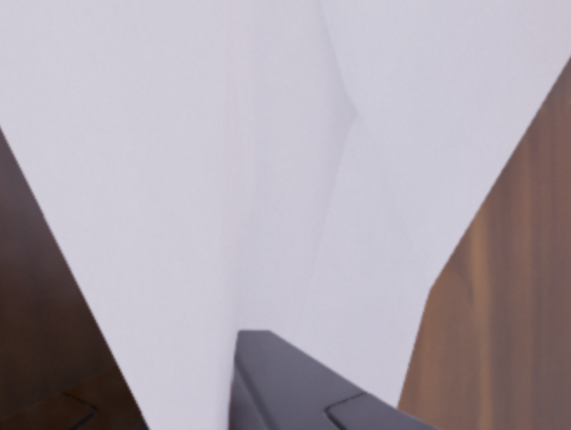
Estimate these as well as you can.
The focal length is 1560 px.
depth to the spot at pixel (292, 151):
23.9 centimeters
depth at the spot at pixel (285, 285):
23.7 centimeters
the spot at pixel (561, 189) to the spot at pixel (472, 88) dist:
6.9 centimeters
